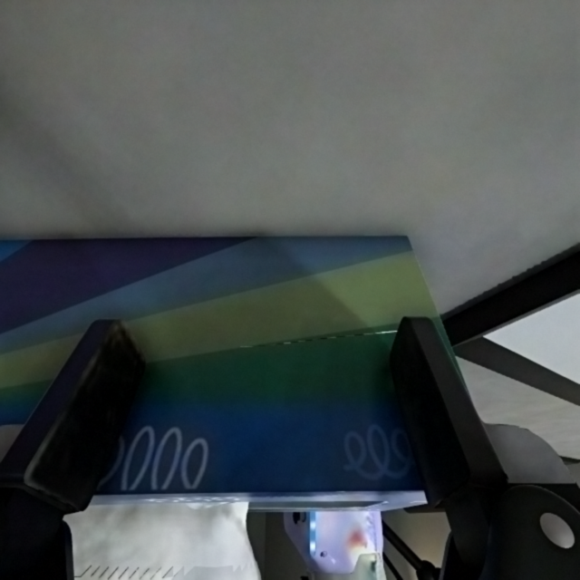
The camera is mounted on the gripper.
The range from the camera to pixel 246,314 is 102 mm.
The range from the camera to pixel 476,8 is 72 mm.
The range from the camera to pixel 434,82 is 84 mm.
The range from the camera to pixel 439,323 is 100 mm.
The range from the camera to pixel 173,365 is 90 mm.
The range from the camera to pixel 460,374 is 89 mm.
By my estimate, pixel 383,213 is 119 mm from the camera.
